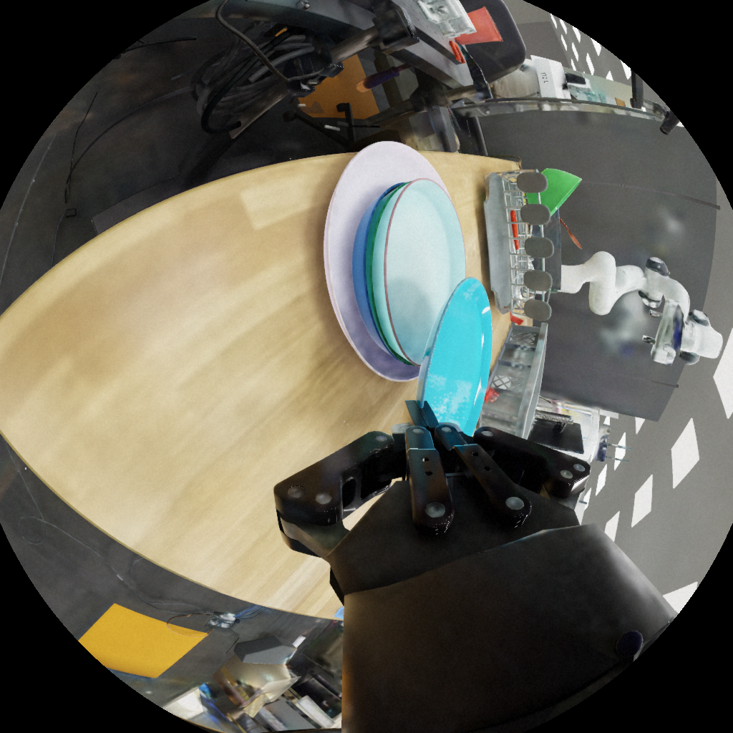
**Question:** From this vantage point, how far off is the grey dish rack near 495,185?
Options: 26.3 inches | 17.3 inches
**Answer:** 17.3 inches

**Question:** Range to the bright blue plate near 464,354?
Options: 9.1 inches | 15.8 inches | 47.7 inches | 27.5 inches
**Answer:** 9.1 inches

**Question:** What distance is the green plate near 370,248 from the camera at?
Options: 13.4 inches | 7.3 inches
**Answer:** 7.3 inches

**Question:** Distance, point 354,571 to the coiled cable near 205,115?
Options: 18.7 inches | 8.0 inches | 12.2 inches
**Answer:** 12.2 inches

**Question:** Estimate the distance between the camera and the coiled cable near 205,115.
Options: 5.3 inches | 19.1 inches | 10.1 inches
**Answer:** 5.3 inches

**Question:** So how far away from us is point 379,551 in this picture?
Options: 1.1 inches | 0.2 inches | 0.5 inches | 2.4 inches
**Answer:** 2.4 inches

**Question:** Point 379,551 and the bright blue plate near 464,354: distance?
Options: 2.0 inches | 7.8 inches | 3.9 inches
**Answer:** 7.8 inches

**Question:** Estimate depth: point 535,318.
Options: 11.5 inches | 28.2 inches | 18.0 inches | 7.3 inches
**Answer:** 18.0 inches

